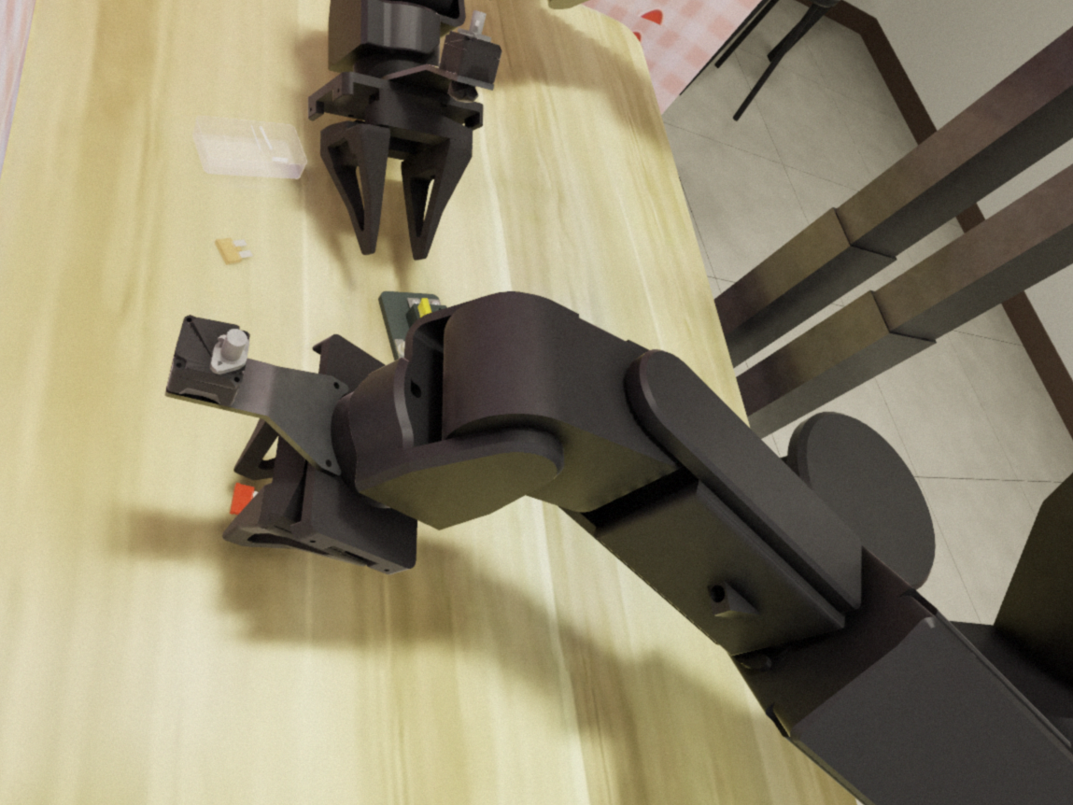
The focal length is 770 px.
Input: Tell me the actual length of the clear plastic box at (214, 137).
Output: 7.5 centimeters
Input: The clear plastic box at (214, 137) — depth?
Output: 53.7 centimeters
